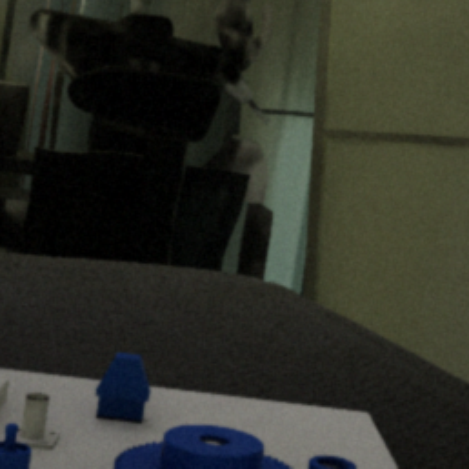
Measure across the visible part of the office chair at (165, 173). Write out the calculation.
True size ~ 44.0 cm
Endpoints: (34, 154), (247, 185)
Size in pixels = sqrt((247 - 34)**2 + (185 - 154)**2) = 215 px
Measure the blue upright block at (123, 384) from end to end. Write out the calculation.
True size ~ 2.8 cm
Endpoints: (119, 421), (127, 354)
Size in pixels = sqrt((127 - 119)**2 + (421 - 354)**2) = 67 px
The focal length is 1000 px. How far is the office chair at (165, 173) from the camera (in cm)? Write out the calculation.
Depth = focal length * true size / size in pixels = 1000 * 44.0 / 215 = 204.7 cm
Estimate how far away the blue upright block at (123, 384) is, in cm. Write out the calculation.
Depth = focal length * true size / size in pixels = 1000 * 2.8 / 67 = 41.8 cm
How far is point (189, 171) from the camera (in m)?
2.104
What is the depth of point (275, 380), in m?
0.545
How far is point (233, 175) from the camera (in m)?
2.132
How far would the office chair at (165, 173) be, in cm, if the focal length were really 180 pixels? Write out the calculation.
Depth = focal length * true size / size in pixels = 180 * 44.0 / 215 = 36.8 cm
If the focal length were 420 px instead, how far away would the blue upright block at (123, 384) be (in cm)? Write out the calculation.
Depth = focal length * true size / size in pixels = 420 * 2.8 / 67 = 17.6 cm
